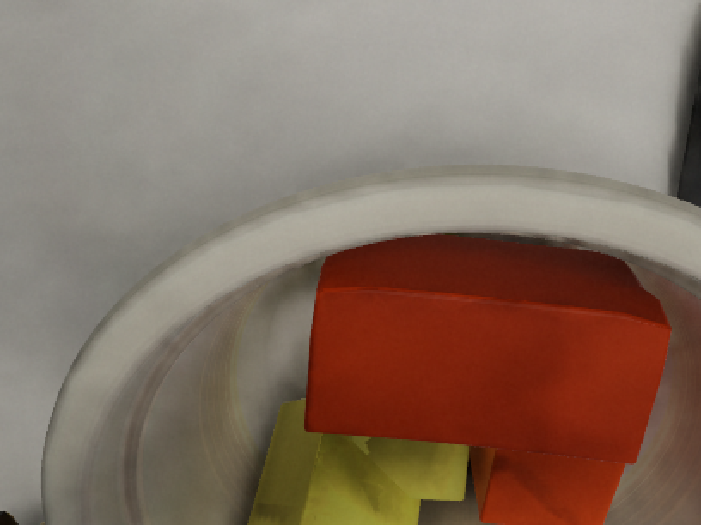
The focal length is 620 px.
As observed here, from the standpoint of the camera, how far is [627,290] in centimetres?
10.7

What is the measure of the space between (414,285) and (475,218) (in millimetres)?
22

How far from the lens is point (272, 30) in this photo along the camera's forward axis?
0.13 m

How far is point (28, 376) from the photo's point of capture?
0.19 meters

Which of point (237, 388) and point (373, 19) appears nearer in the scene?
point (373, 19)

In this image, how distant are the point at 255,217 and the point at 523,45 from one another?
7.7 cm

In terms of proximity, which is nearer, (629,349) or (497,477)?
(629,349)

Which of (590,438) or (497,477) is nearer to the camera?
(590,438)

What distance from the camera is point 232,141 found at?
0.15 metres

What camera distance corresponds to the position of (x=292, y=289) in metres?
0.16

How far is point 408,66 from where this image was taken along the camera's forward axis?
0.441ft

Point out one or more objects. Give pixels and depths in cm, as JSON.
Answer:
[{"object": "long red block", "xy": [478, 302], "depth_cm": 10.0}]

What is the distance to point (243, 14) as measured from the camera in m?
0.13

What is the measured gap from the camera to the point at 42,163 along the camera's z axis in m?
0.15

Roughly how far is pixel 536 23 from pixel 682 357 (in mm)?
84

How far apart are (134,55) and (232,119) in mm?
24

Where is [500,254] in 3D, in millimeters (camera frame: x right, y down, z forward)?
(29, -2, 118)

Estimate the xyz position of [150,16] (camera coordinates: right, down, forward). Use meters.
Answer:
(-0.043, -0.053, 0.135)
